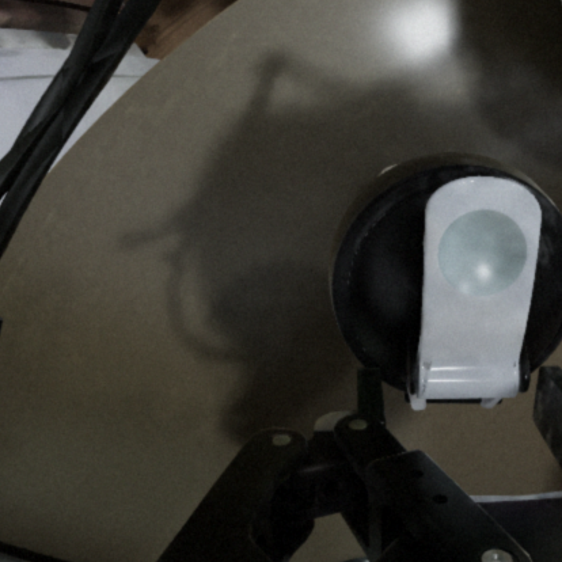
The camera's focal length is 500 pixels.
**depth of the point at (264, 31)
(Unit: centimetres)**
28.1 centimetres

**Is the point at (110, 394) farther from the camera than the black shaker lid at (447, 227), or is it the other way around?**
The point at (110, 394)

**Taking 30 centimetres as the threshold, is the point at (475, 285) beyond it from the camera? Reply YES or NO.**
NO

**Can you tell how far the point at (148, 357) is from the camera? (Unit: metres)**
0.371 metres

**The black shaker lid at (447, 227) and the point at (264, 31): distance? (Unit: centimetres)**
20.8 centimetres

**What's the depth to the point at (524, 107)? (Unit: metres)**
0.269 metres

